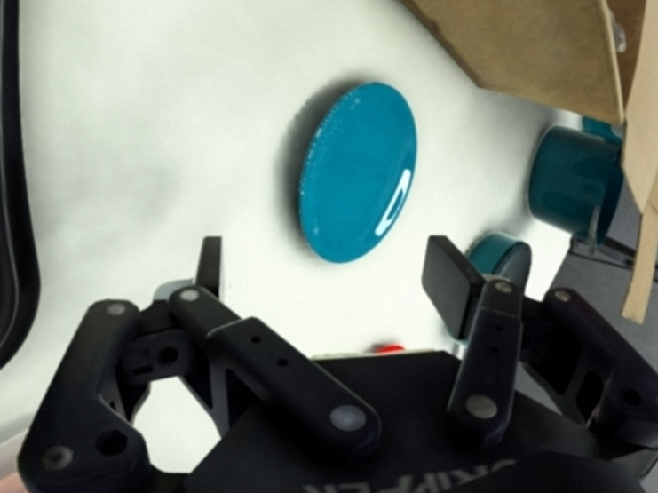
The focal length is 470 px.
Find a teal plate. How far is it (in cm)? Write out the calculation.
Position in the image: (346, 169)
Edge pixels: (328, 261), (387, 84)
Size in pixels = sqrt((387 - 328)**2 + (261 - 84)**2) = 187 px
Actual size ~ 9.7 cm
Distance from the camera = focal length * actual size / size in pixels = 470 * 9.7 / 187 = 24.4 cm
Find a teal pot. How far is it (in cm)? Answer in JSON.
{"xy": [578, 200], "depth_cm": 36.5}
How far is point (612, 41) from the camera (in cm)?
15.0
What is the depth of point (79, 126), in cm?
15.1
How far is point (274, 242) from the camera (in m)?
0.231
